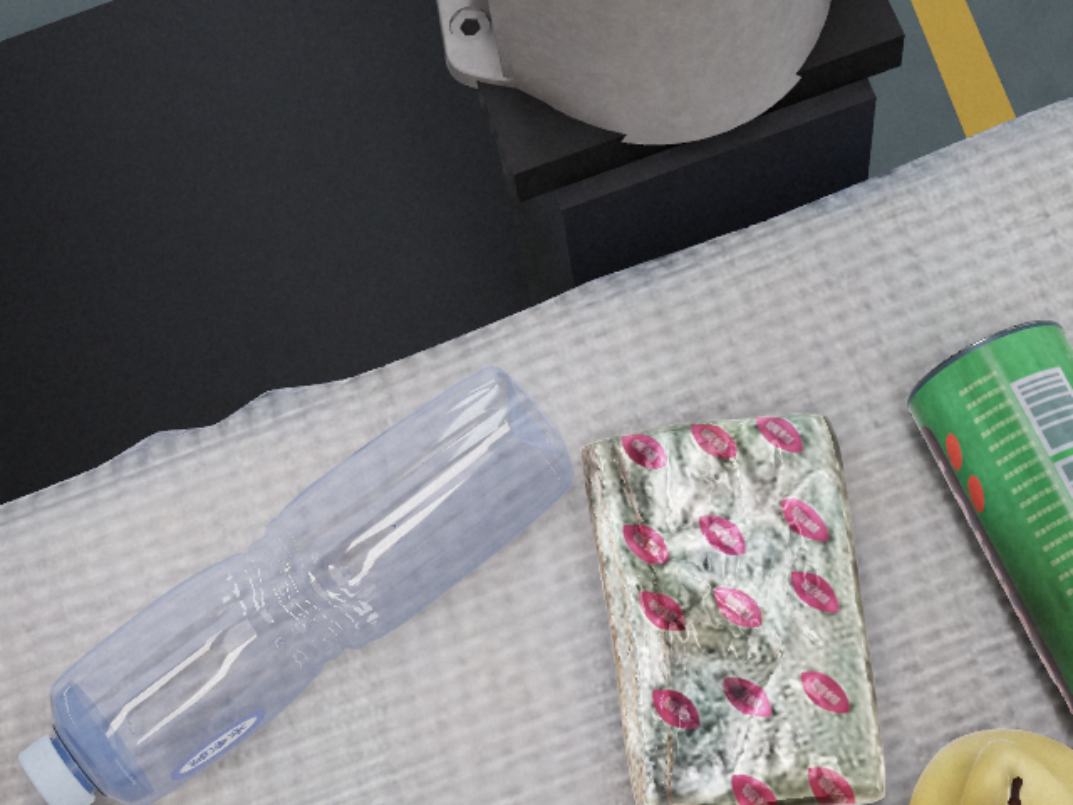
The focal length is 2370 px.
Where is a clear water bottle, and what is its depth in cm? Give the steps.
Location: (497, 483)
Opposite edges: (69, 768), (545, 414)
Apparent size = sqrt((545 - 69)^2 + (768 - 414)^2) = 593 px
Actual size ≈ 21.7 cm
Depth = focal length * actual size / apparent size = 2370 * 21.7 / 593 = 86.7 cm
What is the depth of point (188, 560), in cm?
93.5
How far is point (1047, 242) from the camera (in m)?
0.956
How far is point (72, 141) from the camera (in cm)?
166.2
